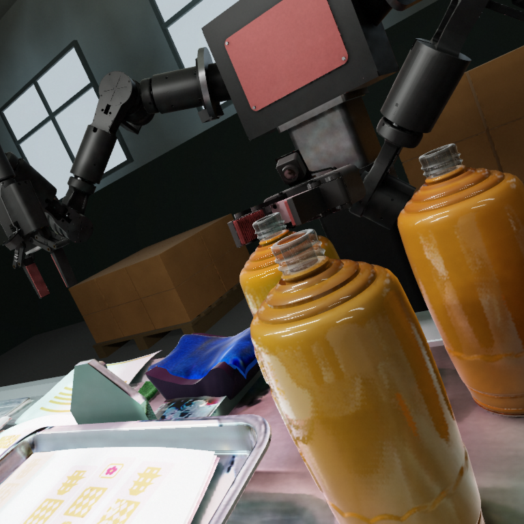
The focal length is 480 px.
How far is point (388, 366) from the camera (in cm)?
22.3
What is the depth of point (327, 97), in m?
0.98
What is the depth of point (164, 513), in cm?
32.1
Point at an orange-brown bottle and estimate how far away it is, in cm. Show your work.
Location: (375, 409)
Opposite edges: (283, 420), (434, 360)
Size in the image = √((434 - 283)² + (420 - 360)²) = 162 px
Actual size ≈ 8.2 cm
Distance = focal length × actual size / size in the image = 480 × 8.2 / 162 = 24.3 cm
